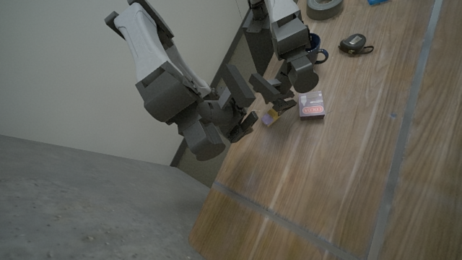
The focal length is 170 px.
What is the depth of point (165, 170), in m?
1.411
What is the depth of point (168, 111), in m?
0.267
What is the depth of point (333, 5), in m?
0.645
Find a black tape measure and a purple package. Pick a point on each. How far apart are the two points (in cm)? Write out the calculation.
Black tape measure: pixel (353, 45), depth ≈ 58.1 cm
Purple package: pixel (310, 112), depth ≈ 56.1 cm
Gap across the image ≈ 27.5 cm
Depth gap = 58.1 − 56.1 = 2.0 cm
Distance = √(gap across the image² + depth gap²) = √(27.5² + 2.0²) = 27.6 cm
